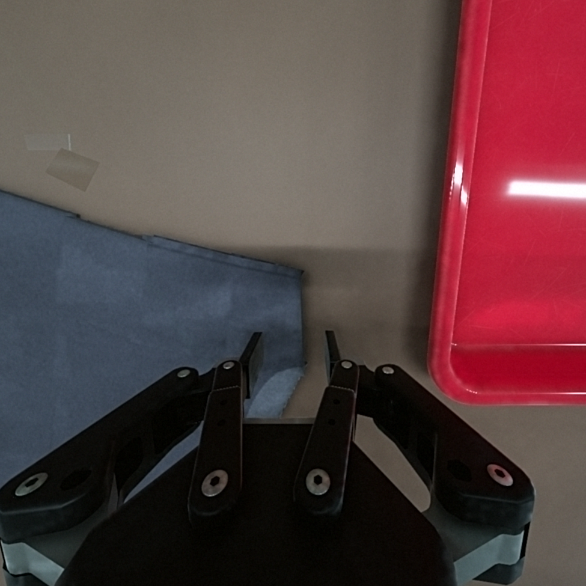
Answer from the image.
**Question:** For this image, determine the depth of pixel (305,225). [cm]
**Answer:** Its depth is about 16.9 centimetres.

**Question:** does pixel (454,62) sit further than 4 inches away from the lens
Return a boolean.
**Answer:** True

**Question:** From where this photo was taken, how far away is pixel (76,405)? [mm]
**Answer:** Around 238 millimetres.

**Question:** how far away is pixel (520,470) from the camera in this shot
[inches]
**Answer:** 2.5 inches.

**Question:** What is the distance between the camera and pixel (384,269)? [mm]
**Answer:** Around 174 millimetres.

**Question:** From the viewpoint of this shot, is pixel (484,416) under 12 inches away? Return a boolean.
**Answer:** True

